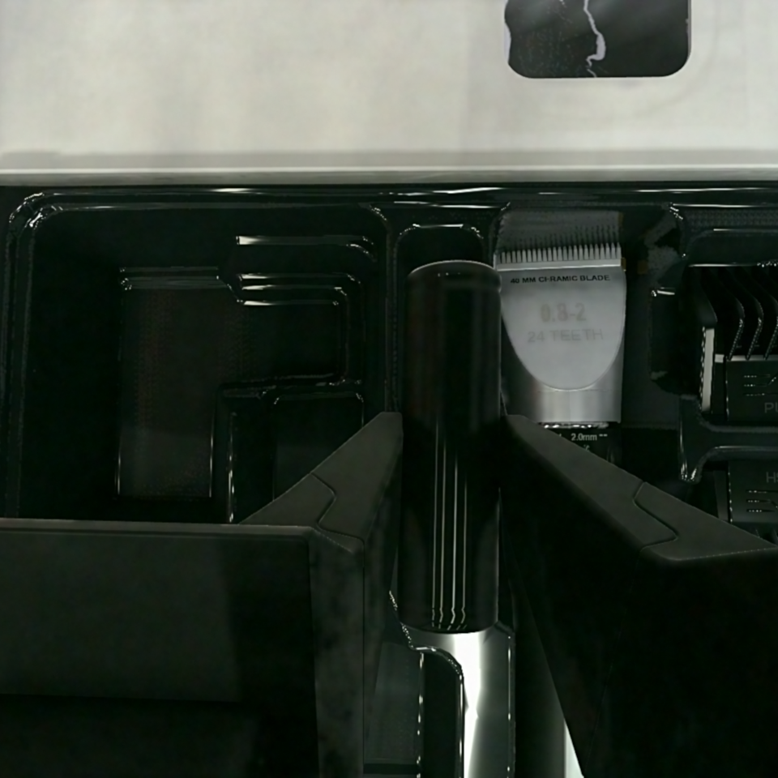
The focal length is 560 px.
how far forward must the claw go to be level with the black guide comb at pixel [750, 383]
Use inches. -> I'd say 2.0 inches.
Determine whether the black guide comb at pixel [750, 383] is positioned to the right of the gripper in the frame. -> yes
